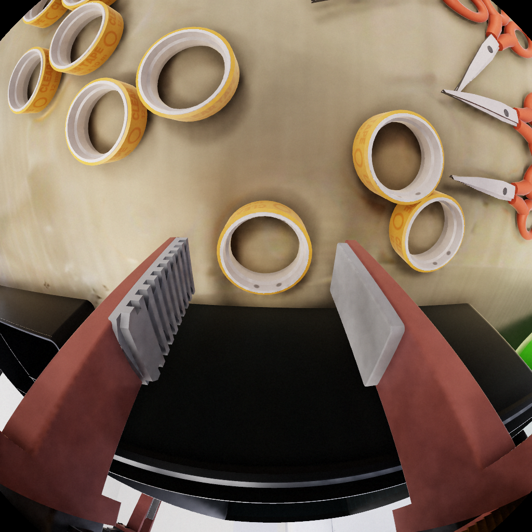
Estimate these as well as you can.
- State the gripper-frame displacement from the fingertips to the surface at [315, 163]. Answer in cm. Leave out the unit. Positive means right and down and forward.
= (+1.9, -3.2, +2.2)
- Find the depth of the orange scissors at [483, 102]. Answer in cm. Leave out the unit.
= 5.5
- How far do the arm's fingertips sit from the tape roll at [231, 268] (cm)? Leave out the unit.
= 1.9
